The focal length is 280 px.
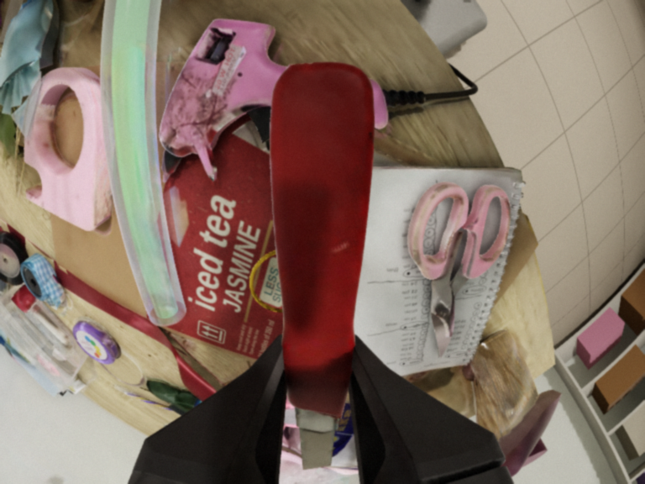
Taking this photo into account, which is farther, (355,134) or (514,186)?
(514,186)

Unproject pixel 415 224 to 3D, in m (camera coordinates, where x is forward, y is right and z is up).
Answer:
(0.168, 0.058, 0.011)

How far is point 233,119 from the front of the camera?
14.2 centimetres

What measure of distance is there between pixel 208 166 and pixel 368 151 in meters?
0.11

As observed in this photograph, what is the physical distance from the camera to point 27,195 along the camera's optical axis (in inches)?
5.62

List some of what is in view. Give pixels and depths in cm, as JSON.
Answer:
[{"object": "pink tape dispenser", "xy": [86, 194], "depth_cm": 14.8}, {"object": "red utility knife", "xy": [324, 245], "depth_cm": 7.9}, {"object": "pink glue gun", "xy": [233, 55], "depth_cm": 11.8}, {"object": "iridescent curved strip", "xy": [127, 143], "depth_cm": 12.7}, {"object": "pink handled scissors", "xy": [476, 267], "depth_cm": 18.2}, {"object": "purple ribbon roll", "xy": [96, 347], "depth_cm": 24.1}]

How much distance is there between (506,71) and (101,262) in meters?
1.20

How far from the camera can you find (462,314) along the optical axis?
0.22 meters

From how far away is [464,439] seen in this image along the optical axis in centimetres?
4.0

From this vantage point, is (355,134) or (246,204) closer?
(355,134)

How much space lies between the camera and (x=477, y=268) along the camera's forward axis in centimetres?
18.3

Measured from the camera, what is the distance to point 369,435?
0.08 meters

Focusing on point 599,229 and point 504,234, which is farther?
point 599,229

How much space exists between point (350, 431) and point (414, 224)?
0.24 meters

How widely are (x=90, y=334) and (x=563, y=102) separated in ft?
5.03

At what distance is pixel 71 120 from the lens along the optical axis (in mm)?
143

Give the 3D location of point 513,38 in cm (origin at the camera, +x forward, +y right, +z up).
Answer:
(65.8, 70.0, 74.7)

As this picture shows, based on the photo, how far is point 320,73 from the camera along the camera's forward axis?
6.2 centimetres
